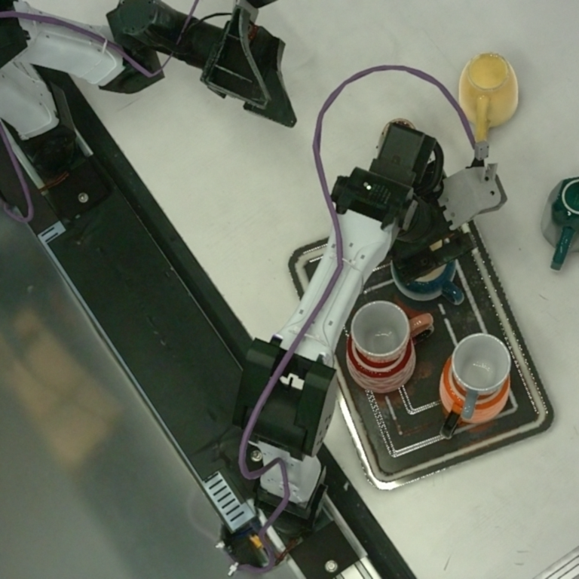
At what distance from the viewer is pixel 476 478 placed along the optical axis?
1.780 m

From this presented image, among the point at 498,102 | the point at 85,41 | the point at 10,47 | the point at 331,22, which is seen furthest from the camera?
the point at 331,22

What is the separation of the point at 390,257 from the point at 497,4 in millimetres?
497

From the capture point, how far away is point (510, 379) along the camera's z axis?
1808mm

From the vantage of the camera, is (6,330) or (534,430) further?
(6,330)

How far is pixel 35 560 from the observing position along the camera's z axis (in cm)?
180.5

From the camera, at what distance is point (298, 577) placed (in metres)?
1.768

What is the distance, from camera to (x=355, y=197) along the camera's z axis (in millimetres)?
1471

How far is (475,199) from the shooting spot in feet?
5.223

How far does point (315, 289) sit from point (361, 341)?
0.312 m

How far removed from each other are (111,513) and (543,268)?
0.660 meters

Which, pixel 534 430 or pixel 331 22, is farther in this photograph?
pixel 331 22

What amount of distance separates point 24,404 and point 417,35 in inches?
29.62

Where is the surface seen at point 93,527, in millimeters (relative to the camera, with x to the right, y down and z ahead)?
(-257, 313, 1809)

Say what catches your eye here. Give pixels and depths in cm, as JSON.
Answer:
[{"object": "yellow mug", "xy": [500, 86], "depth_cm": 180.7}, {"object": "pink mug", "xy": [393, 329], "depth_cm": 173.9}]

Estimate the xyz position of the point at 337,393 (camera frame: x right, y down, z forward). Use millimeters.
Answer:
(63, 136, 1812)

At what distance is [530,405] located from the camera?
1797mm

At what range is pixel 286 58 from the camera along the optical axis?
77.24 inches
